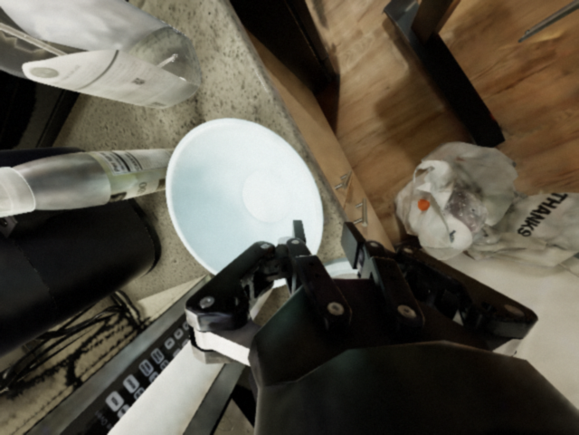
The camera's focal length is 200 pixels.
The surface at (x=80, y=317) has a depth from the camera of 46.0cm.
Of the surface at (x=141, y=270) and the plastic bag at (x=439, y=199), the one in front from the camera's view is the surface at (x=141, y=270).
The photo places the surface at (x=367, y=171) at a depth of 103.5cm.
